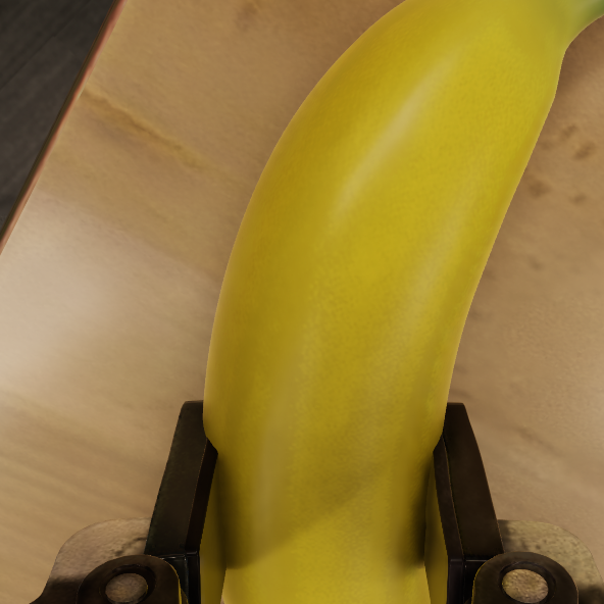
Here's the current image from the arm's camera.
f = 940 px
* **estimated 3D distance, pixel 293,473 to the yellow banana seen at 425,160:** 2 inches
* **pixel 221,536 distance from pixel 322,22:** 3 inches
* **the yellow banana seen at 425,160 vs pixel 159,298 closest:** The yellow banana seen at 425,160
